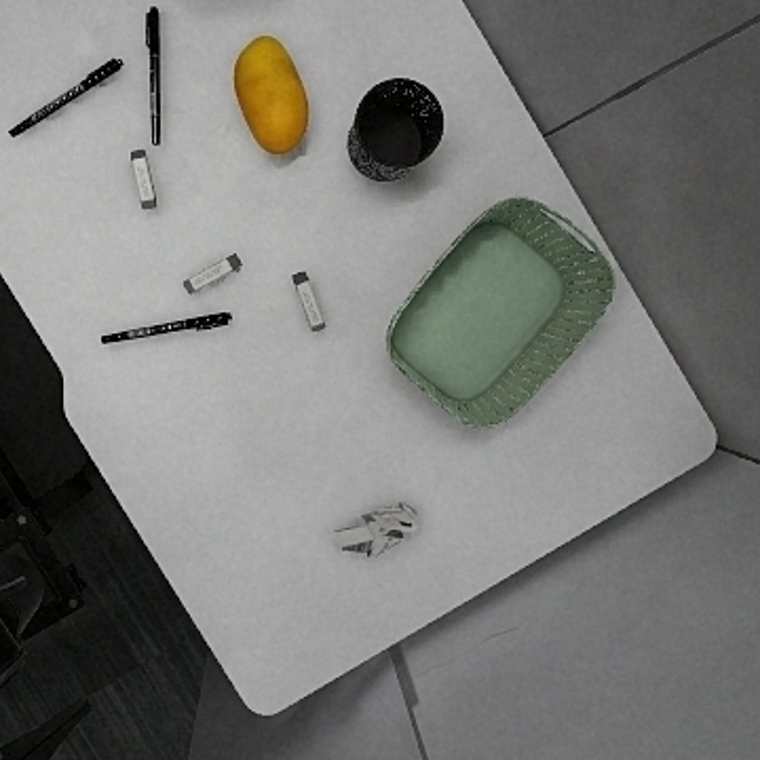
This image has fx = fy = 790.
The yellow mango at pixel <267, 112> is approximately 3 inches in width.
The picture puts the crumpled waste paper at a depth of 33 inches.
The longest side of the yellow mango at pixel <267, 112> is approximately 5 inches.
The black mesh pen holder appears at a camera distance of 33 inches.
The distance separating the black mesh pen holder at pixel <397, 140> and the crumpled waste paper at pixel <372, 543> is roughly 17 inches.
